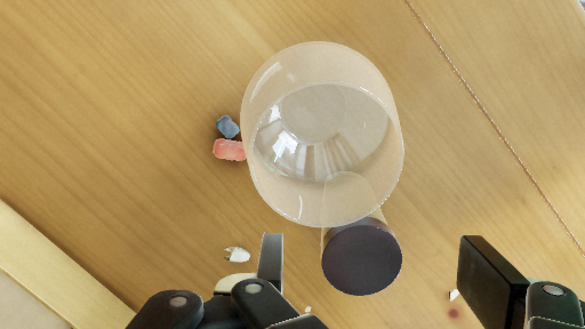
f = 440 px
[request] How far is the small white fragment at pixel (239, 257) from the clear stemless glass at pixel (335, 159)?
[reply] Around 109 millimeters.
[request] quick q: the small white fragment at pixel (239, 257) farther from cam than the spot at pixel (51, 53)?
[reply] Yep.
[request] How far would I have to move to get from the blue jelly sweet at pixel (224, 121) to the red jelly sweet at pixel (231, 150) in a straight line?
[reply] Close to 20 millimeters.
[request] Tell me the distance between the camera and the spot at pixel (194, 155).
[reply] Looks like 308 millimeters.
